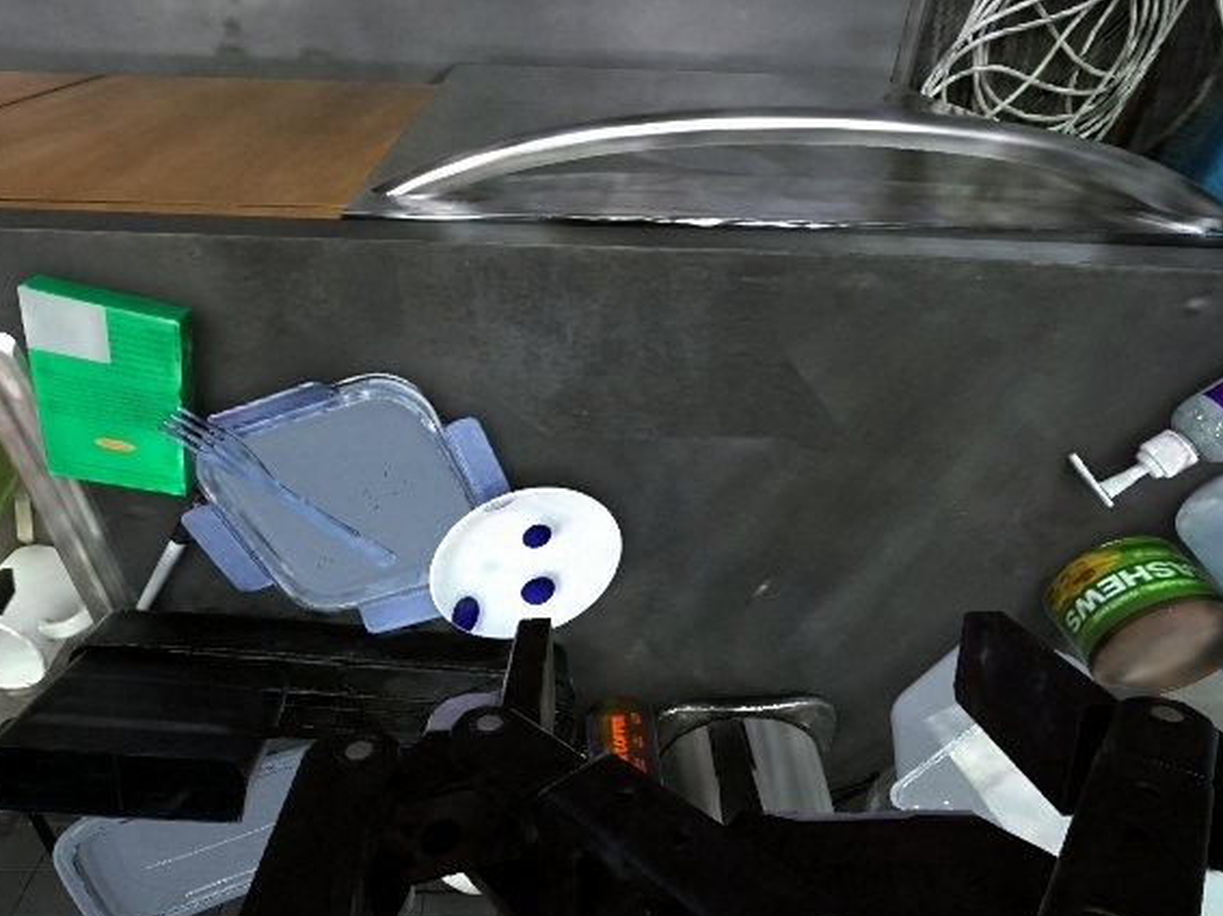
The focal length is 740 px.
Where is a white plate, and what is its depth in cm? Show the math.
Pixel: (532, 577)
Opposite edges: (430, 581), (622, 541)
Apparent size = sqrt((622 - 430)**2 + (581 - 541)**2) = 196 px
Actual size ~ 13.9 cm
Distance = focal length * actual size / apparent size = 740 * 13.9 / 196 = 52.5 cm
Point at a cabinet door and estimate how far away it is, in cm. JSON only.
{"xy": [208, 145], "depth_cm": 68.5}
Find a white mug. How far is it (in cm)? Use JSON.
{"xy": [18, 590], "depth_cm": 65.3}
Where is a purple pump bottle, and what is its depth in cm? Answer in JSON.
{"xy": [1200, 426], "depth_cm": 46.3}
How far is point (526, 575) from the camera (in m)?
0.546
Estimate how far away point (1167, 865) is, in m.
0.076
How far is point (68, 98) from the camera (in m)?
0.850
